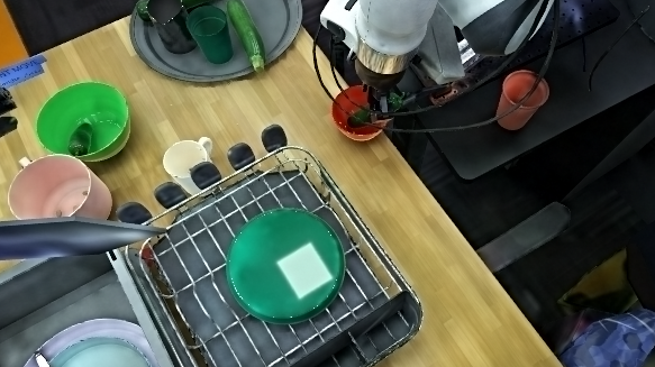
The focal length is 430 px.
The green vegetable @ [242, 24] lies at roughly 85.7cm from the camera.
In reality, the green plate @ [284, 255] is 17.9cm wide.
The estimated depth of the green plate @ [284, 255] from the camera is 65.0cm.
